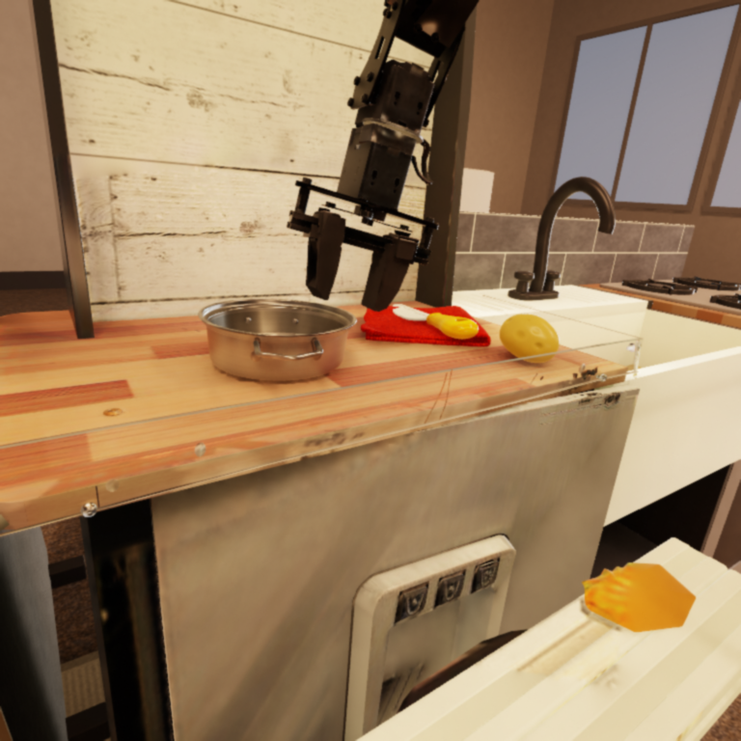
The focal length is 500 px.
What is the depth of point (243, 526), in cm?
24.0
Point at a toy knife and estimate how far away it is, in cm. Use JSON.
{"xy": [467, 327], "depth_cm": 37.8}
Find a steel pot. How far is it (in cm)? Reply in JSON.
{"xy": [273, 341], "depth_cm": 27.5}
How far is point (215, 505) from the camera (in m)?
0.230
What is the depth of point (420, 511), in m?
0.291
